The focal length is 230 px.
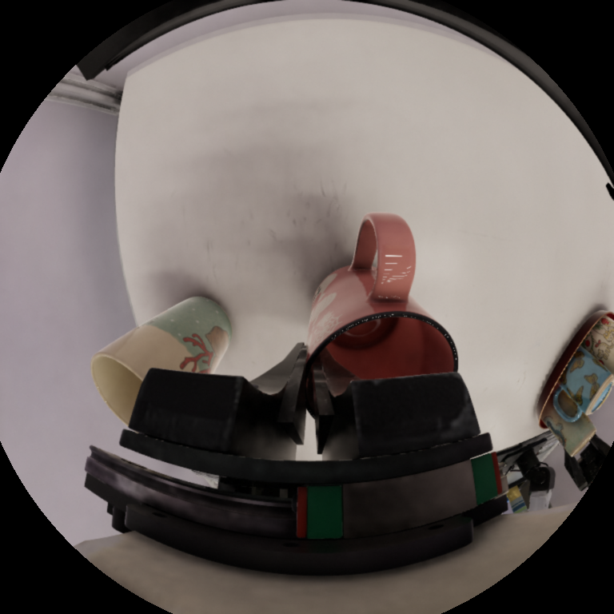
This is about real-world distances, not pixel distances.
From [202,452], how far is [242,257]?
217 mm

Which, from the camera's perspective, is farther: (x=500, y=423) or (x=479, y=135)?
(x=500, y=423)

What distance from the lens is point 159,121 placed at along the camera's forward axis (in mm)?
166

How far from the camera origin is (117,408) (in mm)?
143

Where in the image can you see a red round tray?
(550, 389)

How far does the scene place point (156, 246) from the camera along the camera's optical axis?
225 mm

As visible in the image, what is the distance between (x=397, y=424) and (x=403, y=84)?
0.274m

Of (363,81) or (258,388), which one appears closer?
(258,388)

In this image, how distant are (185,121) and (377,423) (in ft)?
0.962

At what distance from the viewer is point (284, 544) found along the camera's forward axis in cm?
1.9

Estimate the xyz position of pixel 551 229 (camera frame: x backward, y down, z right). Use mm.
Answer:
(-165, -101, 318)

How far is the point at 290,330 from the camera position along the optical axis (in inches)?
9.82

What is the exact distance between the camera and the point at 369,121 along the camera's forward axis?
0.528 feet

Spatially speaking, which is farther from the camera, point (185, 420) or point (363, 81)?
point (363, 81)

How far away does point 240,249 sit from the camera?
0.722 ft

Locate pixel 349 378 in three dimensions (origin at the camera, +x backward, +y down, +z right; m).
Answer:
(-0.082, 0.027, 0.016)

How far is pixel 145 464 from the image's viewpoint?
30.7 centimetres

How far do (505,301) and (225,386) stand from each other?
315mm
